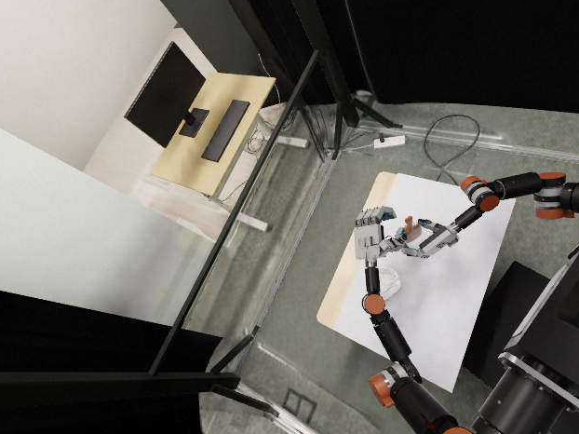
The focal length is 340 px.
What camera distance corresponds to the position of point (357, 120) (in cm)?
254.5

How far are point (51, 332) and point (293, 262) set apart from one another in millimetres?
1415

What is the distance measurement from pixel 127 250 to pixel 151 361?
24.71 inches

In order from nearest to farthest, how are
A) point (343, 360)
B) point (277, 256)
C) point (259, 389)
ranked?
point (343, 360), point (259, 389), point (277, 256)

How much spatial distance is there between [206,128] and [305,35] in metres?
0.87

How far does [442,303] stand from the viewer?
1.39 metres

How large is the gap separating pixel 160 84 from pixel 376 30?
51.13 inches

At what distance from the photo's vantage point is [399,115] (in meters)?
2.49

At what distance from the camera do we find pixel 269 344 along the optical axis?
2239 mm

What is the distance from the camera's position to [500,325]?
148.1cm

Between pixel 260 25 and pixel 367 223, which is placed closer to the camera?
pixel 367 223

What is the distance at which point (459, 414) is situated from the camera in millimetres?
1718

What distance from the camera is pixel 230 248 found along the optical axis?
264.8cm

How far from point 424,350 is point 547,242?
3.427 ft

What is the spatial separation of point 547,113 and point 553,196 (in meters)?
1.24

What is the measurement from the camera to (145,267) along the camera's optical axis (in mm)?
2109

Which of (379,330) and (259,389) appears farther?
(259,389)

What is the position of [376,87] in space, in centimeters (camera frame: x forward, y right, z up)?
(244.0, 61.7, 92.5)

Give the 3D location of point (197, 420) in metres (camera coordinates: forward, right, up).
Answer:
(2.215, -0.587, -1.297)

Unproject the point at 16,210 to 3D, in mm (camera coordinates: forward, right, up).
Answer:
(1463, -1171, 31)

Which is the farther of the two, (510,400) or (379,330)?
(379,330)

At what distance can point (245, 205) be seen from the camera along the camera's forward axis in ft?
8.97

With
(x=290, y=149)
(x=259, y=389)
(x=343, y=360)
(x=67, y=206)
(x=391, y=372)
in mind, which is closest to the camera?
(x=391, y=372)
